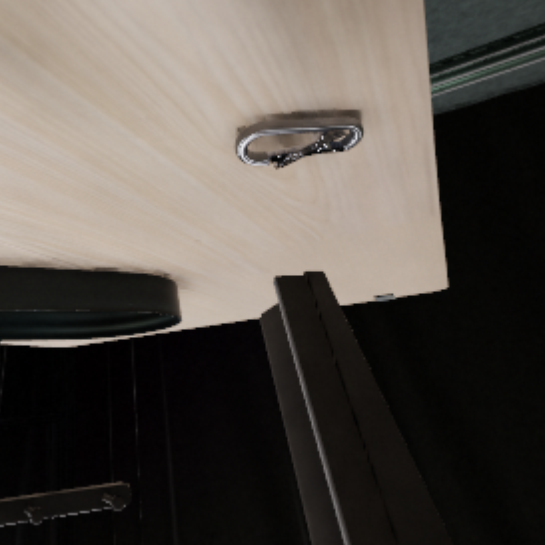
Tell me the distance from the viewpoint to the dark oval tray at 118,298.
1.1 ft
Tell me the distance from the viewpoint to the silver snap hook at 352,124.
0.6 ft
Tell me the distance from the viewpoint to the surface at 458,426.
4.8 ft
Tell me the distance from the viewpoint to the surface at 262,478.
5.2 ft
Tell me the distance from the viewpoint to the surface at 128,444.
5.9 ft
